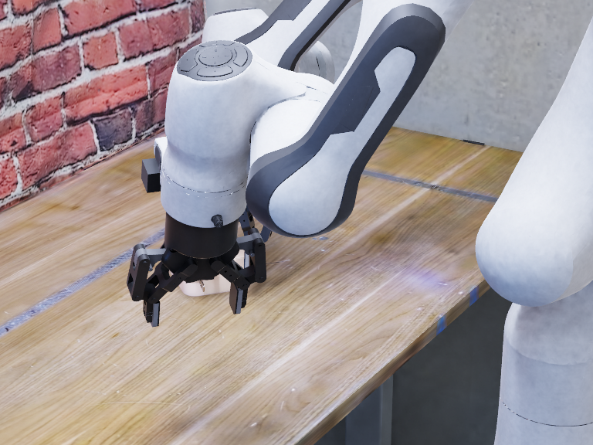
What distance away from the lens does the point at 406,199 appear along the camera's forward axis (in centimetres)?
230.7

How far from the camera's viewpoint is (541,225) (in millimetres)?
1255

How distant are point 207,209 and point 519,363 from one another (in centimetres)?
33.5

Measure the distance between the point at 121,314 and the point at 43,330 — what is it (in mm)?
107

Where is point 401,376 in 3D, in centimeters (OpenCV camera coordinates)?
(20.1, 29.5, 280.0)

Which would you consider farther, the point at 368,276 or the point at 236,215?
the point at 368,276

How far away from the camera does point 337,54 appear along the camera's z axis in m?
2.635

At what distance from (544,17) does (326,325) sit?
0.771 m

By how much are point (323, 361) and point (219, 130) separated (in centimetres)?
53.4

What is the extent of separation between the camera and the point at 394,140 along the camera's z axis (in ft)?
8.387

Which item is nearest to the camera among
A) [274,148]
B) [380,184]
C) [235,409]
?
[274,148]

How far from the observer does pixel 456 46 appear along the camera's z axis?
250.2cm

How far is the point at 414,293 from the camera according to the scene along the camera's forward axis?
6.562 ft

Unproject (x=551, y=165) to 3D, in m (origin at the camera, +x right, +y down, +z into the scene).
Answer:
(0.222, -0.049, 1.275)

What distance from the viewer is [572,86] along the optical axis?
1.275 meters

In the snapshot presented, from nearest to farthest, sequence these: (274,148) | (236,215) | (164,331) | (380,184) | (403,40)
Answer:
(403,40)
(274,148)
(236,215)
(164,331)
(380,184)

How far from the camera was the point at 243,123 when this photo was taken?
138.0 cm

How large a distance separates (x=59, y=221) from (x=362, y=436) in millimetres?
878

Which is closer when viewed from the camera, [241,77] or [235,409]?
[241,77]

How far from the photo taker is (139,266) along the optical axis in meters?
1.493

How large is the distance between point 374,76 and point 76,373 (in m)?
0.700

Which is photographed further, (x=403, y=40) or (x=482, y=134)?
(x=482, y=134)

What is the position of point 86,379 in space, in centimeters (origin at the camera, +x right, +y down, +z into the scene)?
(-25.7, 19.2, 177.7)
